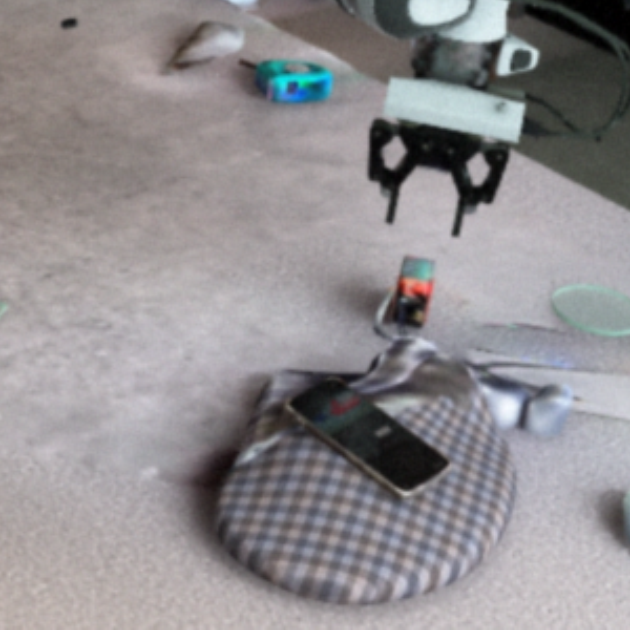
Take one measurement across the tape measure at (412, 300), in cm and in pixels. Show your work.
Physical span: about 4.9 cm
Endpoints: (386, 289), (427, 307)
Apparent span = sqrt((427 - 386)^2 + (307 - 289)^2) = 45 px
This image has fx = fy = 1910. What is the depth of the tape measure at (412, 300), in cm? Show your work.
Distance from the camera = focal length * physical span / apparent span = 1910 * 4.9 / 45 = 208.0 cm
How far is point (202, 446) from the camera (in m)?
1.76
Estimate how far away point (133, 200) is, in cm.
217.8
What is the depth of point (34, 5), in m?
2.66
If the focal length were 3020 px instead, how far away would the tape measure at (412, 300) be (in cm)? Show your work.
Distance from the camera = focal length * physical span / apparent span = 3020 * 4.9 / 45 = 328.8 cm
